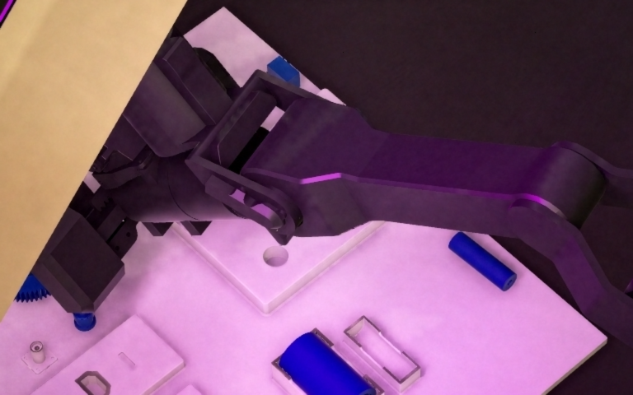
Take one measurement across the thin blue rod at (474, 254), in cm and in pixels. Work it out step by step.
Actual size ≈ 5.2 cm
Opposite edges: (452, 237), (512, 284)
Size in the image = √((512 − 452)² + (284 − 237)²) = 76 px
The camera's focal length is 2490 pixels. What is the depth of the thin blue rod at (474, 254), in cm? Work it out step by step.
Distance from the camera = focal length × actual size / size in the image = 2490 × 5.2 / 76 = 170.4 cm
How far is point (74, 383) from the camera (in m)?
1.611
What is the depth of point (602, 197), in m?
1.331
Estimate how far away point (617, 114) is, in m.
1.738
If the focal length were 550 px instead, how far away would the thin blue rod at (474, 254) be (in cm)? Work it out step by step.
Distance from the camera = focal length × actual size / size in the image = 550 × 5.2 / 76 = 37.6 cm
